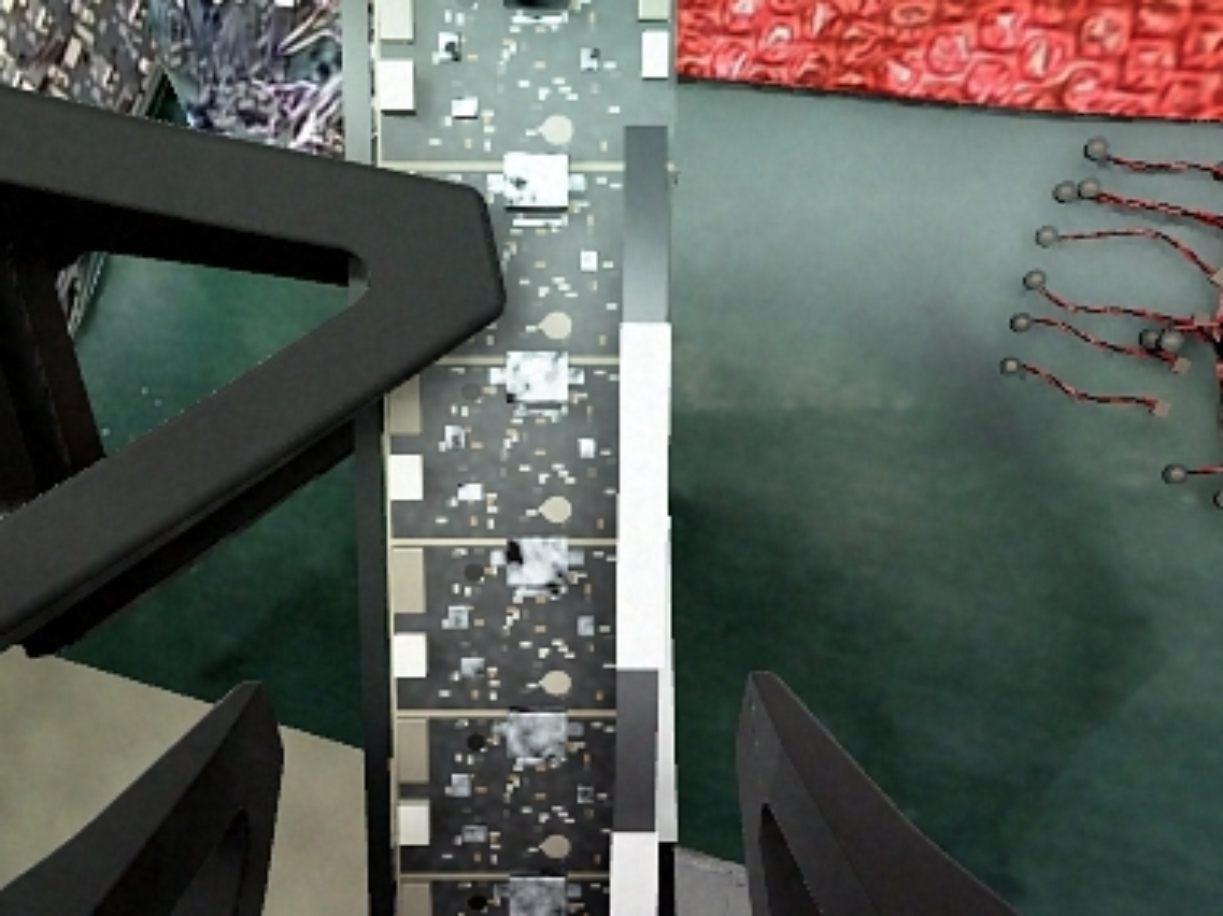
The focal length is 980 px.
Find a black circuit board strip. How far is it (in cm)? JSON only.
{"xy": [524, 772], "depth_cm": 12.8}
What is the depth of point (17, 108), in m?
0.100
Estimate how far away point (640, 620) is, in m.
0.116
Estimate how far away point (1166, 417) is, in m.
0.226
